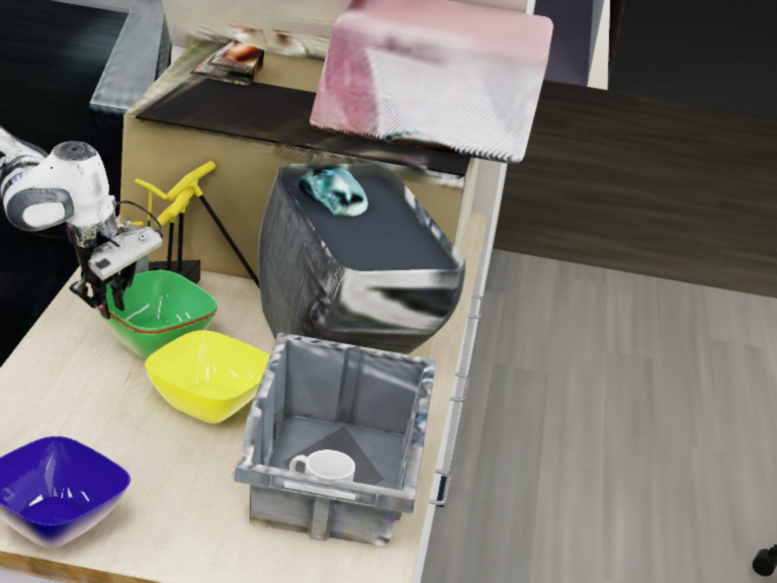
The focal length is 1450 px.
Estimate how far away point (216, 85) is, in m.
3.147
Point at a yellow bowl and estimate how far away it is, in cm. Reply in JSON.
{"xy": [226, 379], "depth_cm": 267.8}
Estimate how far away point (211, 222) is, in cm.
302.7
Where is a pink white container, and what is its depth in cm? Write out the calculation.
Location: (451, 91)
Edge pixels: (325, 55), (540, 92)
Apparent size = sqrt((540 - 325)^2 + (92 - 55)^2) = 218 px
Real size ≈ 43.3 cm
Depth = focal length * real size / apparent size = 1450 * 43.3 / 218 = 288.0 cm
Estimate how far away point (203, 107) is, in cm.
302.2
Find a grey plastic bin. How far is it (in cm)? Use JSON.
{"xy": [281, 419], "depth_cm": 257.2}
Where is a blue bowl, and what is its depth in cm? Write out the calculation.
Location: (32, 481)
Edge pixels: (4, 455), (101, 520)
Apparent size = sqrt((101 - 4)^2 + (520 - 455)^2) = 117 px
Real size ≈ 19.2 cm
Depth = focal length * real size / apparent size = 1450 * 19.2 / 117 = 237.9 cm
